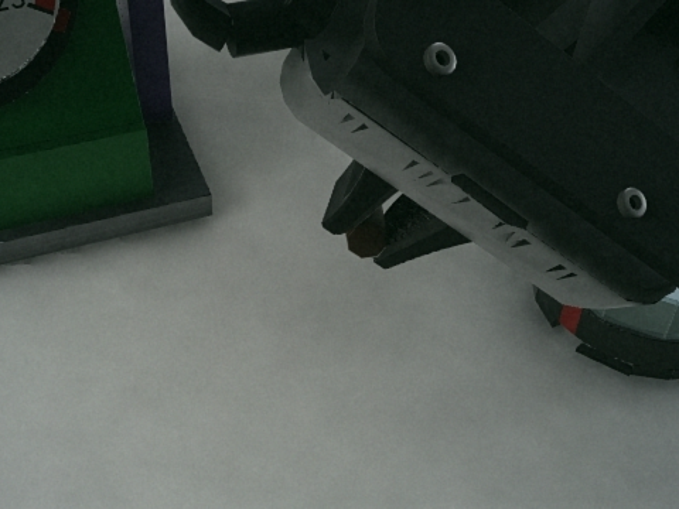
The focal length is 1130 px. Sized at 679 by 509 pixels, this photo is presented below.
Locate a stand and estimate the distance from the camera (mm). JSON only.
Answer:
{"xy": [60, 153], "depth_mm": 417}

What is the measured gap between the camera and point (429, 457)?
387 mm

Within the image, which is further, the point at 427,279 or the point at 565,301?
the point at 427,279

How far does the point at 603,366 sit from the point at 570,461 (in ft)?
0.148

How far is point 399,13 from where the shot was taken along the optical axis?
191 millimetres

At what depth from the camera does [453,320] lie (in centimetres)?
42.9

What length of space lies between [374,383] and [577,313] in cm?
7.8

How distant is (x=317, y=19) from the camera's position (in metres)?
0.193

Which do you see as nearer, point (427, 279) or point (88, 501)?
point (88, 501)

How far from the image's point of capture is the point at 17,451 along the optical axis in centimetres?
38.1

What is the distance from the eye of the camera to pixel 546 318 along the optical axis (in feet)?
1.407

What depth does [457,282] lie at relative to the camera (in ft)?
1.453

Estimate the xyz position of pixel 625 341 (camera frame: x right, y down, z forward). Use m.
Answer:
(0.102, 0.031, 0.402)

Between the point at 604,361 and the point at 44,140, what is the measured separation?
221 millimetres

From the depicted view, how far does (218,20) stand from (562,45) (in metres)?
0.082

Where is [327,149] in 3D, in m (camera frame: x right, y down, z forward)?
(-0.005, -0.046, 0.494)

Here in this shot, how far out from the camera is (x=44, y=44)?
0.411 metres

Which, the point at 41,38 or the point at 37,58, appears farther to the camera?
the point at 37,58
